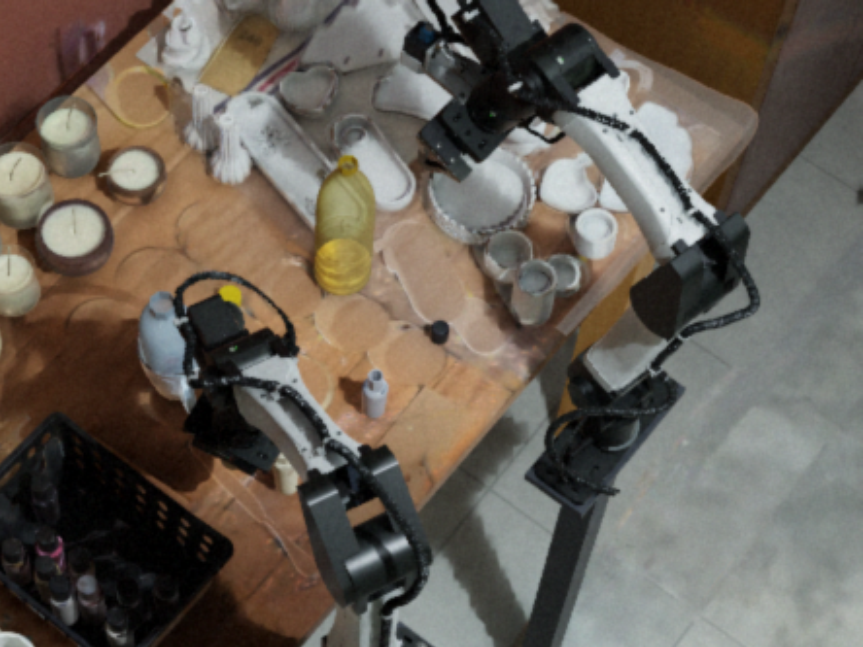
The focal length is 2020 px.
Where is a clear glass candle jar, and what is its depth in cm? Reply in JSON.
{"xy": [10, 292], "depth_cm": 232.8}
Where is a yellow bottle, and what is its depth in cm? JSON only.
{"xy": [333, 249], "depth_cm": 231.7}
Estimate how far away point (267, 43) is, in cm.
258.3
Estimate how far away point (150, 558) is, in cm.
224.0
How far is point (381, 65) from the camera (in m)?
2.573
